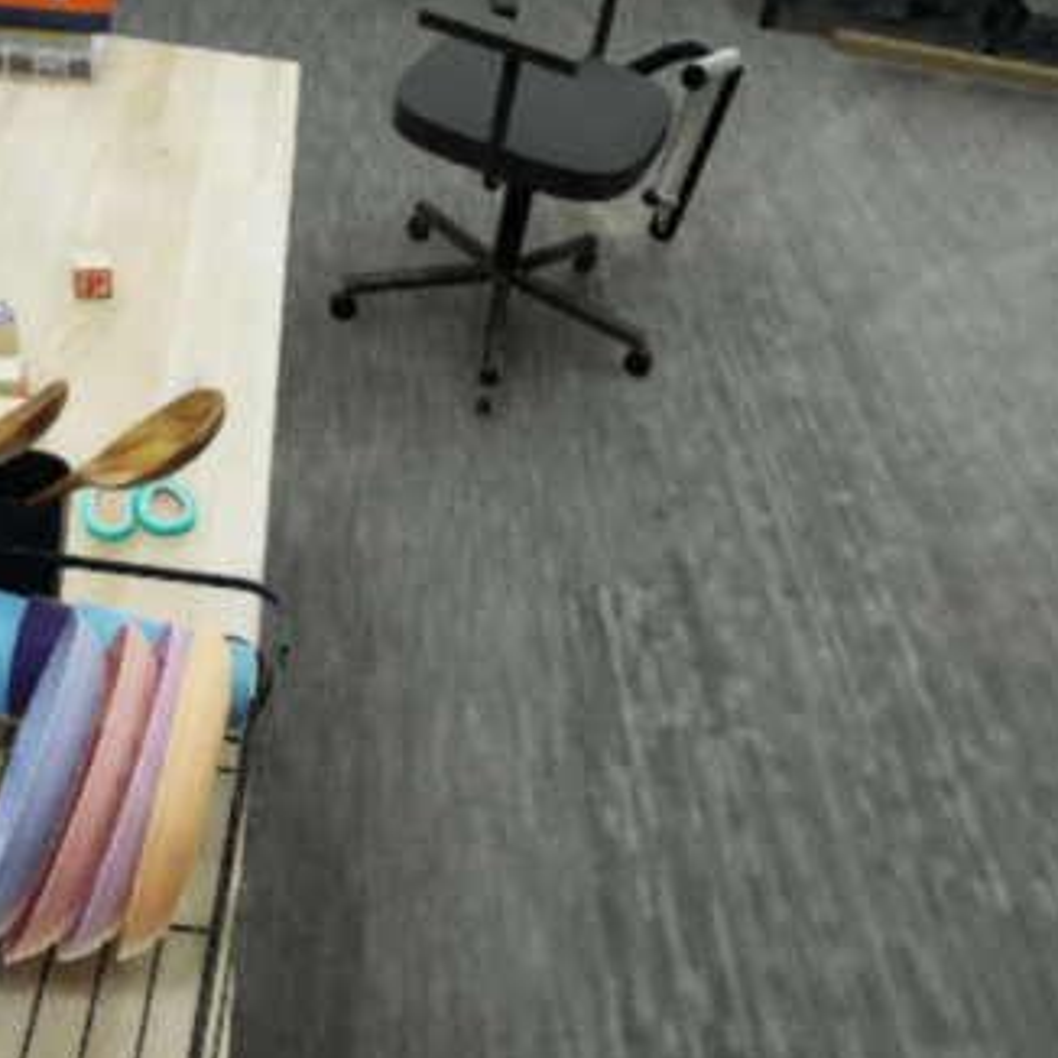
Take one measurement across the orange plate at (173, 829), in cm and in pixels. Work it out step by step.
Real span ≈ 15.0 cm
Edge pixels: (147, 947), (220, 636)
Span in the image = sqrt((220 - 147)^2 + (947 - 636)^2) = 319 px
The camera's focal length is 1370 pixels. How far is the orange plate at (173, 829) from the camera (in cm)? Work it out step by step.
Distance from the camera = focal length * real span / span in the image = 1370 * 15.0 / 319 = 64.4 cm
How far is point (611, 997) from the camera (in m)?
1.72
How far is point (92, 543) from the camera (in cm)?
93.6
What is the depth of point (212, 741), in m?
0.63
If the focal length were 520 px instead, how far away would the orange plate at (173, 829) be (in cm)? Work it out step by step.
Distance from the camera = focal length * real span / span in the image = 520 * 15.0 / 319 = 24.5 cm
